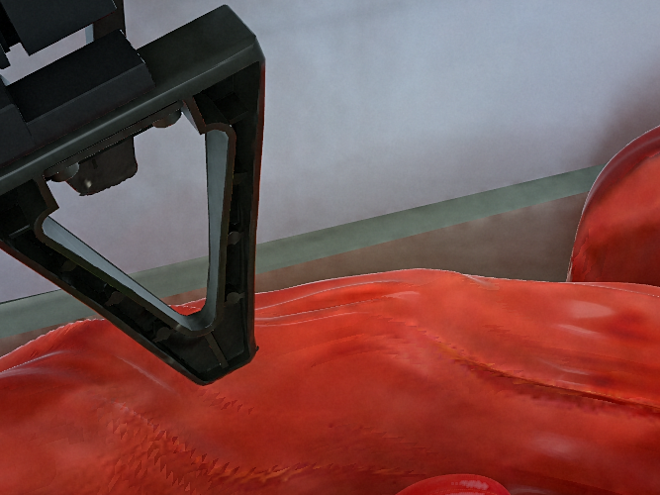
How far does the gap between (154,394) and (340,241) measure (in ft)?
0.365

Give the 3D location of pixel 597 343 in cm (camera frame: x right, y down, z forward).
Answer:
(7.3, 2.6, 59.0)

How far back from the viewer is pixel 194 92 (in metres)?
0.384

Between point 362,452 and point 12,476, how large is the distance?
10.2cm

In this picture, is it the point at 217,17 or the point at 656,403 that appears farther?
the point at 656,403

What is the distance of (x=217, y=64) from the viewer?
38.4 cm

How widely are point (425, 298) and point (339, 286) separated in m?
0.024

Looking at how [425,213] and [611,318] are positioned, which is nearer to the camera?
[611,318]

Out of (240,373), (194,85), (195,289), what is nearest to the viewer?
(194,85)

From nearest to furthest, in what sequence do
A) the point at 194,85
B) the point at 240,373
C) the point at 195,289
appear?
1. the point at 194,85
2. the point at 240,373
3. the point at 195,289

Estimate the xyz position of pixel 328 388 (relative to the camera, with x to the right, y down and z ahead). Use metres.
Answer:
(-0.001, 0.039, 0.590)

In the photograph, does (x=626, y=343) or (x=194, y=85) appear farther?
(x=626, y=343)

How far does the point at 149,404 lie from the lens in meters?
0.575

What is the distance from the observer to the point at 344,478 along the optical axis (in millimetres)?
612

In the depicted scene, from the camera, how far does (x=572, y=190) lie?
0.692 metres

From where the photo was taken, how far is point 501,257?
69.0 cm

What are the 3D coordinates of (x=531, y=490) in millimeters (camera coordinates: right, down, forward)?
(58, 70, 620)

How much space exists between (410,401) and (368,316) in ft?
0.114

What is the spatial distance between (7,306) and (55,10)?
0.257 m

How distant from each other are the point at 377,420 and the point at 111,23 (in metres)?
0.155

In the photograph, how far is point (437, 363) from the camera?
1.954 ft

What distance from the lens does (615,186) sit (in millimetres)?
631

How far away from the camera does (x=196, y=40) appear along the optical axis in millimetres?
392
